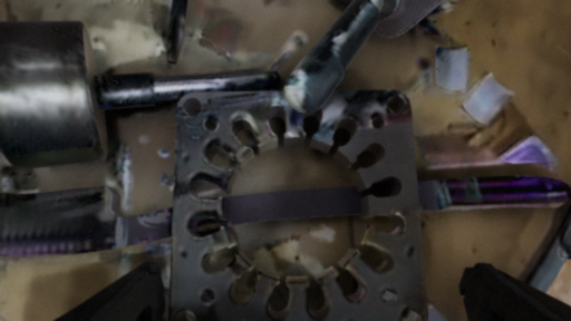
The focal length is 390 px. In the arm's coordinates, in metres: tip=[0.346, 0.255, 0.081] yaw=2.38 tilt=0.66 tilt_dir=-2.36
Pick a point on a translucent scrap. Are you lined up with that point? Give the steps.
Translucent scrap: pixel (530, 155)
Going straight down, the gripper lands at: (309, 271)
Error right in the picture ≈ 0.081 m
Error up in the picture ≈ 0.040 m
Picture right, in the arm's axes = (cos(yaw), sin(yaw)) = (cos(2.38), sin(2.38)) = (-0.724, 0.690)
Picture up, in the arm's axes = (-sin(yaw), cos(yaw)) = (-0.690, -0.724)
Move = error right * picture right + error up * picture up = 0.081 * (-0.724, 0.690) + 0.040 * (-0.690, -0.724) = (-0.086, 0.027) m
New position = tip + move = (0.346, 0.255) + (-0.086, 0.027) = (0.260, 0.282) m
Length of the move = sqrt((-0.086)^2 + 0.027^2) = 0.090 m
Lined up (within 0.02 m)? 0.090 >= 0.02, so no
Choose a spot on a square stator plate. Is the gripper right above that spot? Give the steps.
Square stator plate: pixel (364, 119)
Going straight down, the gripper lands at: (309, 271)
Error right in the picture ≈ 0.017 m
Error up in the picture ≈ 0.048 m
Picture right, in the arm's axes = (cos(yaw), sin(yaw)) = (cos(2.38), sin(2.38)) = (-0.724, 0.690)
Picture up, in the arm's axes = (-sin(yaw), cos(yaw)) = (-0.690, -0.724)
Move = error right * picture right + error up * picture up = 0.017 * (-0.724, 0.690) + 0.048 * (-0.690, -0.724) = (-0.045, -0.023) m
New position = tip + move = (0.346, 0.255) + (-0.045, -0.023) = (0.301, 0.232) m
Length of the move = sqrt((-0.045)^2 + (-0.023)^2) = 0.051 m
Lined up (within 0.02 m)? 0.051 >= 0.02, so no
